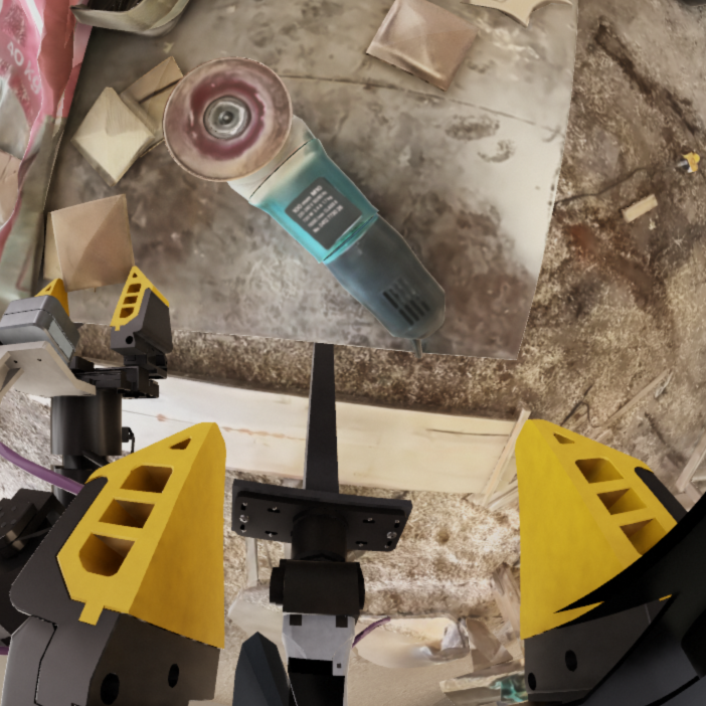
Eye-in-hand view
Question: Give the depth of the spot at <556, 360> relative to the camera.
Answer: 1290 mm

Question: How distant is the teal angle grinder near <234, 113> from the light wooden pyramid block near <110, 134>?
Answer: 151 mm

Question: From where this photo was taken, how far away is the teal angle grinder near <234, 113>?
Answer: 214 mm

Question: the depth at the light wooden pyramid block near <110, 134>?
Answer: 267 mm

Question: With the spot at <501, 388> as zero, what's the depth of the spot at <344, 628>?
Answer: -1042 mm

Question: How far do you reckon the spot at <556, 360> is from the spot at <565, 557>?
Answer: 1387 mm

